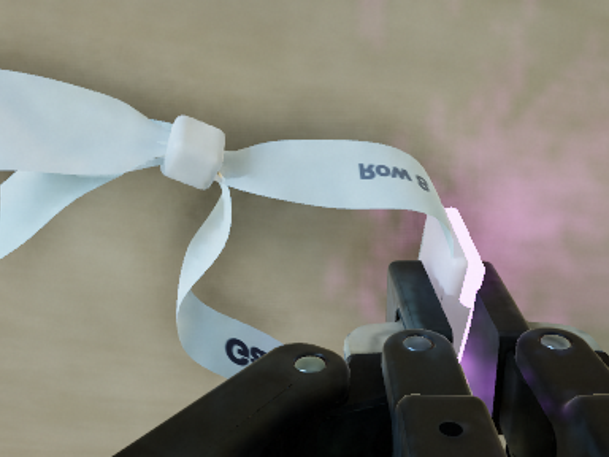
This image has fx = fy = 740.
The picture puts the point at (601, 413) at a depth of 9.5 cm.
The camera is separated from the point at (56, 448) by 21.3 cm.
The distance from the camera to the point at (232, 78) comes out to 15.4 cm.
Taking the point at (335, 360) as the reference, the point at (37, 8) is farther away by 2.5 cm.
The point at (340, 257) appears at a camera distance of 18.3 cm.
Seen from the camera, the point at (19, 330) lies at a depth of 18.7 cm.
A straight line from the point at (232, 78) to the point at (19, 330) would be 8.8 cm long.
